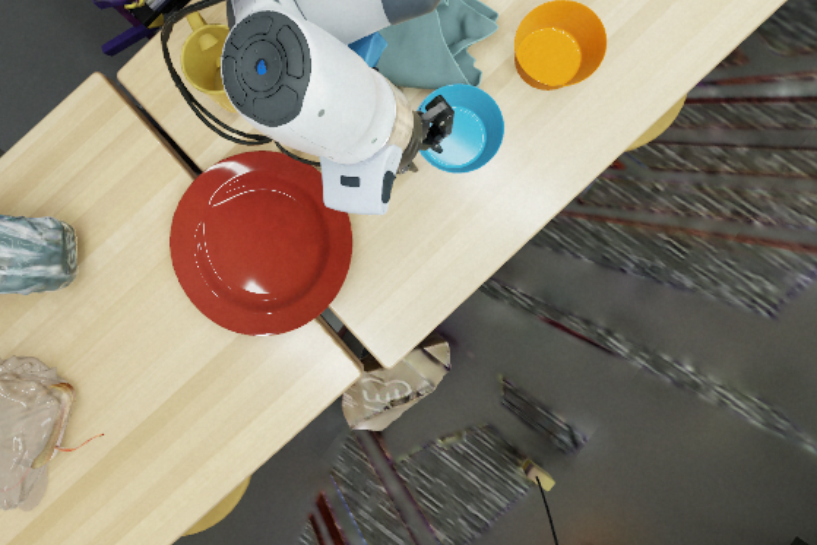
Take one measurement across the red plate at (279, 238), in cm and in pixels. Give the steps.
Real size ≈ 26.0 cm
Opposite edges: (209, 167), (311, 320)
Apparent size = √((311 - 209)² + (320 - 167)²) = 184 px
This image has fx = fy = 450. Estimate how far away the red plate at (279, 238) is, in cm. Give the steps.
Distance = focal length × real size / apparent size = 450 × 26.0 / 184 = 63.6 cm
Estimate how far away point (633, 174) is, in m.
1.572
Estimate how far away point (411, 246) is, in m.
0.652
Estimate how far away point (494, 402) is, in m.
1.571
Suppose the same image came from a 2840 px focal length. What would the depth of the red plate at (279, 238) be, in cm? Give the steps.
Distance = focal length × real size / apparent size = 2840 × 26.0 / 184 = 401.3 cm
